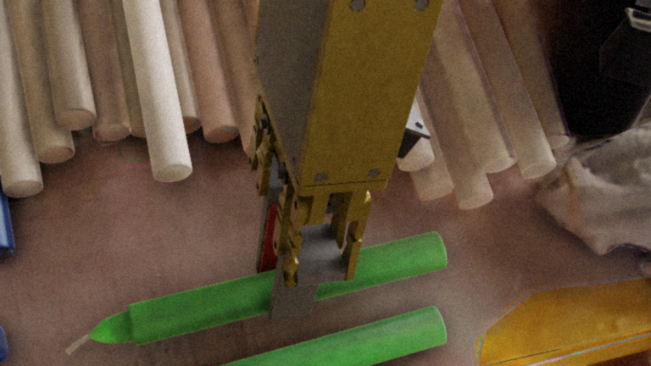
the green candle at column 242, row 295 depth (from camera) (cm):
41
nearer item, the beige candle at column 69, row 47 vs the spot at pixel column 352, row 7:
spot at pixel column 352, row 7
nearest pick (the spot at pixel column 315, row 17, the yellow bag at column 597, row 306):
spot at pixel column 315, row 17
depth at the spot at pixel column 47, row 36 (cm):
48
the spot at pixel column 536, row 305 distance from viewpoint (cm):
45
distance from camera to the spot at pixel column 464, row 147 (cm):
47
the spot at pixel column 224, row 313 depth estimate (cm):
40
